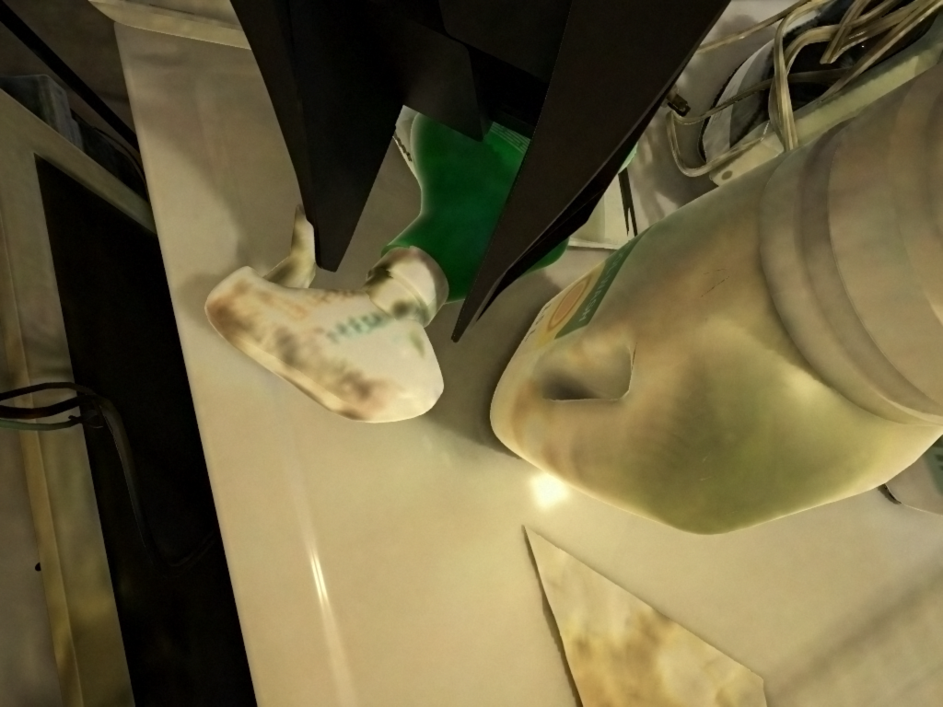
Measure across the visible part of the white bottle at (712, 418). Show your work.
Real span ≈ 10.0 cm
Edge pixels: (626, 243), (764, 522)
Span in the image = √((764 − 626)² + (522 − 243)²) = 311 px
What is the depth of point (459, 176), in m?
0.158
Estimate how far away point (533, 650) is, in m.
0.209
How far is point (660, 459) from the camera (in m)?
0.088
